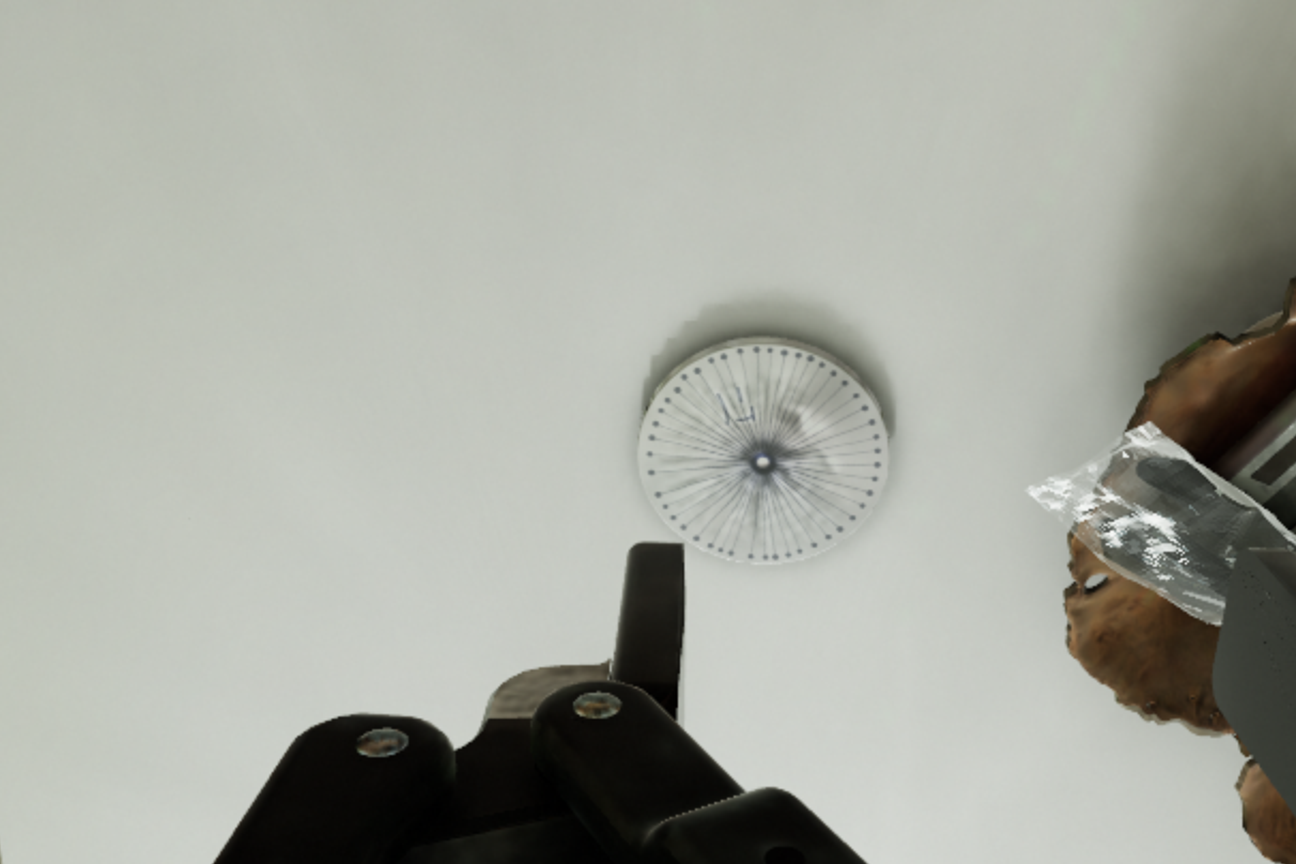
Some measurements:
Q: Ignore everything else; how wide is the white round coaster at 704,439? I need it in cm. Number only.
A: 10
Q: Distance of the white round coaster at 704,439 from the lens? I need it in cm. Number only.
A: 53
